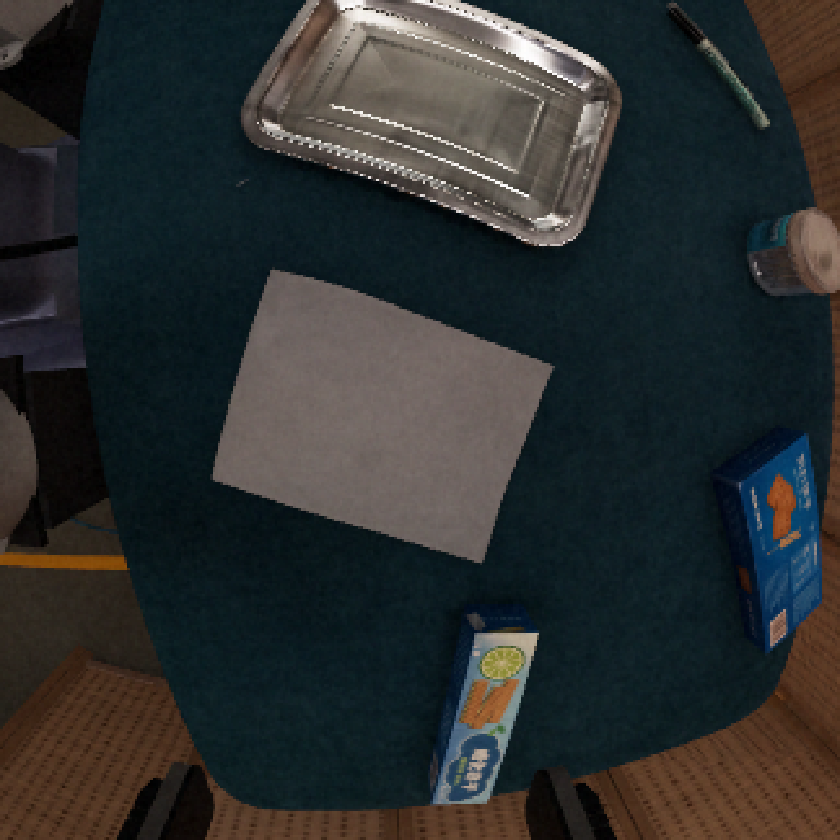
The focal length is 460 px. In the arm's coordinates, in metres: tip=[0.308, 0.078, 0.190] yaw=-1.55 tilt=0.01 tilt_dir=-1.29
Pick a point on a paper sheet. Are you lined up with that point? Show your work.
Paper sheet: pixel (392, 413)
Where the gripper would land: (372, 510)
Gap right in the image ~ 0.014 m
Gap up in the image ~ 0.070 m
Image right, in the arm's axes = (cos(yaw), sin(yaw)) = (cos(-1.55), sin(-1.55)) = (0.021, -1.000)
Image up, in the arm's axes = (-sin(yaw), cos(yaw)) = (1.000, 0.021)
Move = gap right * image right + gap up * image up = 0.014 * (0.021, -1.000) + 0.070 * (1.000, 0.021) = (0.070, -0.013) m
New position = tip + move = (0.308, 0.078) + (0.070, -0.013) = (0.378, 0.065) m
Length of the move = sqrt(0.070**2 + (-0.013)**2) = 0.071 m
Lined up (within 0.02 m)? 0.071 >= 0.02, so no
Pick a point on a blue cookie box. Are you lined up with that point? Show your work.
Blue cookie box: pixel (480, 644)
Where the gripper would land: (372, 510)
Gap right in the image ~ 0.078 m
Gap up in the image ~ -0.090 m
Image right, in the arm's axes = (cos(yaw), sin(yaw)) = (cos(-1.55), sin(-1.55)) = (0.021, -1.000)
Image up, in the arm's axes = (-sin(yaw), cos(yaw)) = (1.000, 0.021)
Move = gap right * image right + gap up * image up = 0.078 * (0.021, -1.000) + (-0.090) * (1.000, 0.021) = (-0.088, -0.080) m
New position = tip + move = (0.308, 0.078) + (-0.088, -0.080) = (0.220, -0.002) m
Length of the move = sqrt((-0.088)**2 + (-0.080)**2) = 0.119 m
Lined up (within 0.02 m)? 0.119 >= 0.02, so no
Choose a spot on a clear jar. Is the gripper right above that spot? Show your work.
Clear jar: pixel (779, 278)
Where the gripper would land: (372, 510)
Gap right in the image ~ 0.342 m
Gap up in the image ~ 0.199 m
Image right, in the arm's axes = (cos(yaw), sin(yaw)) = (cos(-1.55), sin(-1.55)) = (0.021, -1.000)
Image up, in the arm's axes = (-sin(yaw), cos(yaw)) = (1.000, 0.021)
Move = gap right * image right + gap up * image up = 0.342 * (0.021, -1.000) + 0.199 * (1.000, 0.021) = (0.206, -0.338) m
New position = tip + move = (0.308, 0.078) + (0.206, -0.338) = (0.514, -0.260) m
Length of the move = sqrt(0.206**2 + (-0.338)**2) = 0.396 m
Lined up (within 0.02 m)? 0.396 >= 0.02, so no
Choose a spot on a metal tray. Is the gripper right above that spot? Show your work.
Metal tray: pixel (483, 86)
Where the gripper would land: (372, 510)
Gap right in the image ~ 0.085 m
Gap up in the image ~ 0.327 m
Image right, in the arm's axes = (cos(yaw), sin(yaw)) = (cos(-1.55), sin(-1.55)) = (0.021, -1.000)
Image up, in the arm's axes = (-sin(yaw), cos(yaw)) = (1.000, 0.021)
Move = gap right * image right + gap up * image up = 0.085 * (0.021, -1.000) + 0.327 * (1.000, 0.021) = (0.329, -0.078) m
New position = tip + move = (0.308, 0.078) + (0.329, -0.078) = (0.637, 0.000) m
Length of the move = sqrt(0.329**2 + (-0.078)**2) = 0.338 m
Lined up (within 0.02 m)? 0.338 >= 0.02, so no
